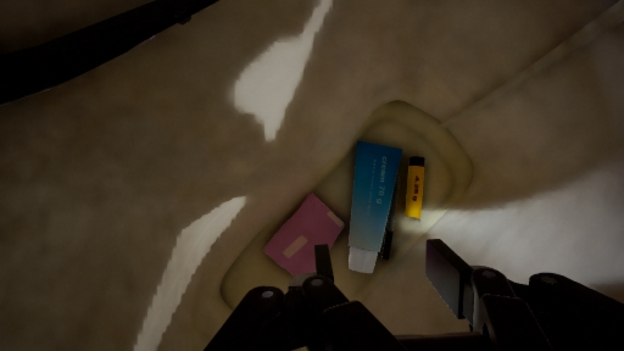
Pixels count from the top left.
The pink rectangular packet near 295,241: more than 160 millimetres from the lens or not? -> Yes.
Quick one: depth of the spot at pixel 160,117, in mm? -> Approximately 128 millimetres.
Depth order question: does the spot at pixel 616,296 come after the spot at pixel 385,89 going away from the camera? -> No.
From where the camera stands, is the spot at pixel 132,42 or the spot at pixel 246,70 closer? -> The spot at pixel 132,42.
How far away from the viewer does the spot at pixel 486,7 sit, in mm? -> Approximately 145 millimetres.
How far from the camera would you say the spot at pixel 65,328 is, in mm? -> Approximately 103 millimetres.
